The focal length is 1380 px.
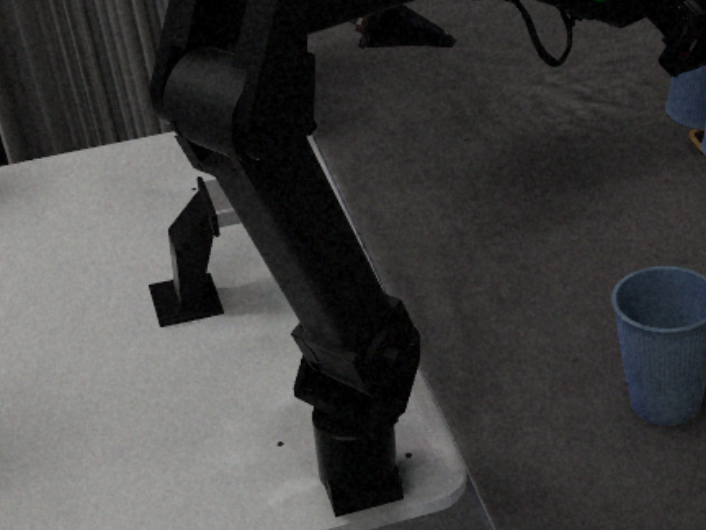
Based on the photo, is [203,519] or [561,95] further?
[561,95]

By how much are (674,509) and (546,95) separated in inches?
25.81

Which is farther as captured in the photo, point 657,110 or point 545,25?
point 545,25

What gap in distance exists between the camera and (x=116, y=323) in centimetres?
129.9

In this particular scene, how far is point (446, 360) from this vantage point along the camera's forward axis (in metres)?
1.213

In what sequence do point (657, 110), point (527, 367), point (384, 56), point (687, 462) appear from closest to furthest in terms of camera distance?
1. point (687, 462)
2. point (527, 367)
3. point (657, 110)
4. point (384, 56)

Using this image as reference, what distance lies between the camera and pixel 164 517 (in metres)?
1.085

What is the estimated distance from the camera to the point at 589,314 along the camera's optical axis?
1.239 metres

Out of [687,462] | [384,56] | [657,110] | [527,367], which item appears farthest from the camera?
[384,56]

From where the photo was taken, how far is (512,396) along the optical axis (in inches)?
45.81

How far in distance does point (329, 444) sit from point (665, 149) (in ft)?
1.966

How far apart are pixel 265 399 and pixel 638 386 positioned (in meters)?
0.315

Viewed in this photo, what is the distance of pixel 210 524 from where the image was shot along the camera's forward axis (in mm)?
1074

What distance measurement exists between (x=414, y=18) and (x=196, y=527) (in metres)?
0.497

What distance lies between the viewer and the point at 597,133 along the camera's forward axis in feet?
4.897

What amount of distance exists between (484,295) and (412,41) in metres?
0.245

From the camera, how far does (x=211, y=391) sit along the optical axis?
3.948 feet

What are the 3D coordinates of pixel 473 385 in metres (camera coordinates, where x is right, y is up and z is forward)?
(0.103, -0.102, 1.182)

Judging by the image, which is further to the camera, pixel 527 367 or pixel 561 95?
pixel 561 95

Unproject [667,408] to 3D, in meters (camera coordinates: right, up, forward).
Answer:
(0.250, -0.114, 1.095)

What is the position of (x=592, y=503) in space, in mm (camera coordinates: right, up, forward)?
(182, -181, 1054)

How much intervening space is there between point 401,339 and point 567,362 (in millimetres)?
232

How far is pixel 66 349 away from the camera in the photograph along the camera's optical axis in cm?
127.4
